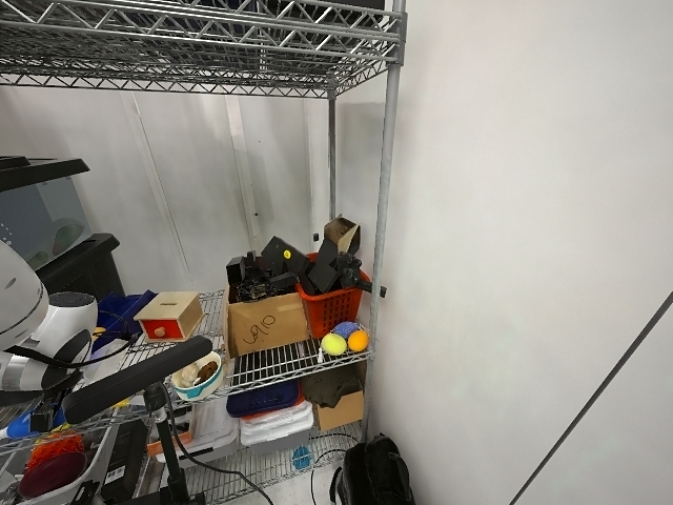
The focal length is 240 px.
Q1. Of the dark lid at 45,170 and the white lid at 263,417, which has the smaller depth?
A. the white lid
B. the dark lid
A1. B

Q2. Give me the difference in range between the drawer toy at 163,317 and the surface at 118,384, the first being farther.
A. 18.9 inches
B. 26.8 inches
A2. A

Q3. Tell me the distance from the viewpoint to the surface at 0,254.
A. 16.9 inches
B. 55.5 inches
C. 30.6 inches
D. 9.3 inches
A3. D

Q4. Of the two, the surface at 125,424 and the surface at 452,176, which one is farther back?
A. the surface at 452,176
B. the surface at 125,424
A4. B

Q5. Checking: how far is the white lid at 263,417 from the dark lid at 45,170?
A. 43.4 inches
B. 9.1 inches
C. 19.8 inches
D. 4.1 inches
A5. A

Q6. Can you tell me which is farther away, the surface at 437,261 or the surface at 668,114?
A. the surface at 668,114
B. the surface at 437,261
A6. B

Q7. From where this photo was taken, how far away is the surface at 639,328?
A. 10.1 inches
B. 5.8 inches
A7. A

